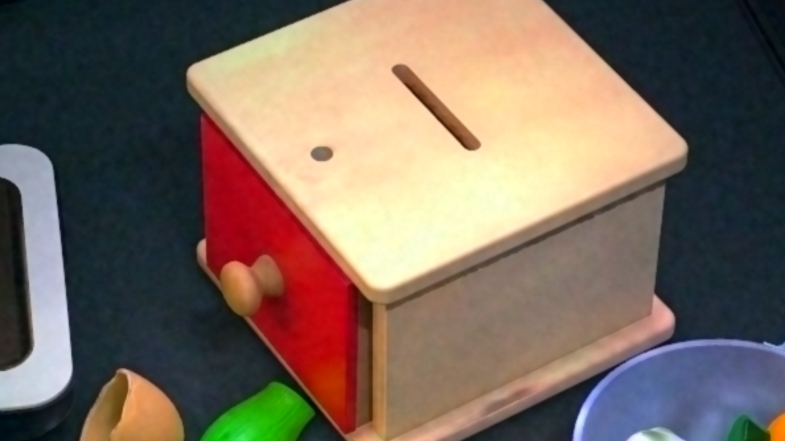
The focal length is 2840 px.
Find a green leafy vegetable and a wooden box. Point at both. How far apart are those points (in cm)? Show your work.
Green leafy vegetable: pixel (263, 432), depth ≈ 115.3 cm
Wooden box: pixel (471, 287), depth ≈ 111.3 cm
Difference in the image plane ≈ 10.3 cm
Depth difference = 115.3 − 111.3 = 4.0 cm
Total distance = √(difference in the image plane² + depth difference²) = √(10.3² + 4.0²) = 11.0 cm
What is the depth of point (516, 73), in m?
1.155
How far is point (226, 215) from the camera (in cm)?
116.8
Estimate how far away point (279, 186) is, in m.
1.110
